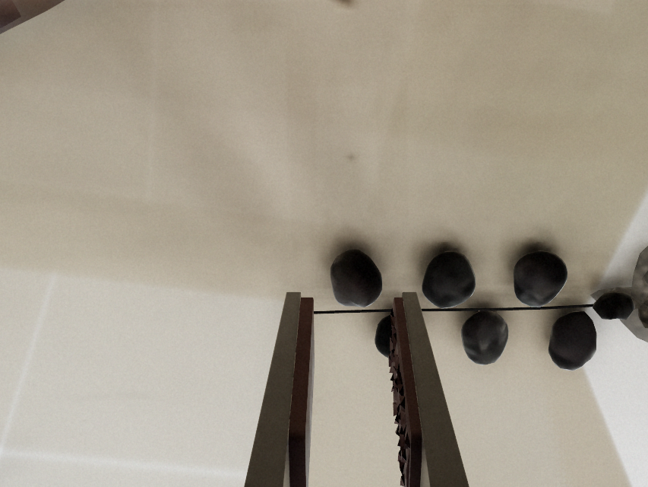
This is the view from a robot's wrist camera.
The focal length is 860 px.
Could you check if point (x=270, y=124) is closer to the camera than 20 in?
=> yes
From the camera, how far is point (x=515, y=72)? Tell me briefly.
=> Measured from the camera, point (x=515, y=72) is 7.1 in away.
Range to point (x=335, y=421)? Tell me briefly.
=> Point (x=335, y=421) sits 10.3 in from the camera.
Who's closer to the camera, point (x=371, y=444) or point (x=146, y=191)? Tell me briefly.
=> In the depth comparison of point (x=371, y=444) and point (x=146, y=191), the closer one is point (x=146, y=191).
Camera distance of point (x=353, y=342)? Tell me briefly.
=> The z-distance from the camera to point (x=353, y=342) is 9.3 in.
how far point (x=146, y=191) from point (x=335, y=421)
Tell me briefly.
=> The estimated distance from point (x=335, y=421) to point (x=146, y=191) is 3.9 in.
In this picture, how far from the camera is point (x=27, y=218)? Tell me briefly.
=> Point (x=27, y=218) has a depth from the camera of 8.2 in.
